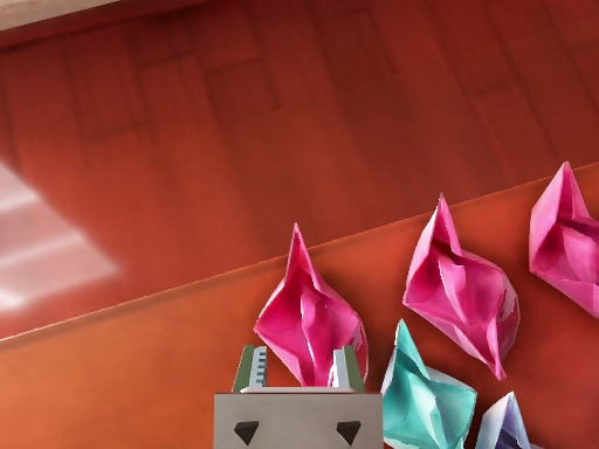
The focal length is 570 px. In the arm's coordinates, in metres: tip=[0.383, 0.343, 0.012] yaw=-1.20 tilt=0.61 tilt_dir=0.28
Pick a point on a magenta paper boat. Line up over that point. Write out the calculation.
Magenta paper boat: pixel (490, 324)
Spot straight below the gripper: (291, 383)
Error right in the image ≈ 0.082 m
Error up in the image ≈ 0.024 m
Image right, in the arm's axes = (cos(yaw), sin(yaw)) = (cos(-1.20), sin(-1.20)) = (0.362, -0.932)
Image up, in the arm's axes = (-sin(yaw), cos(yaw)) = (0.932, 0.362)
Move = error right × image right + error up × image up = 0.082 × (0.362, -0.932) + 0.024 × (0.932, 0.362) = (0.052, -0.068) m
Target = tip + move = (0.383, 0.343) + (0.052, -0.068) = (0.435, 0.275) m
Distance to move = √(0.052² + (-0.068)²) = 0.086 m
Already lined up (within 0.02 m)? 0.086 ≥ 0.02, so no
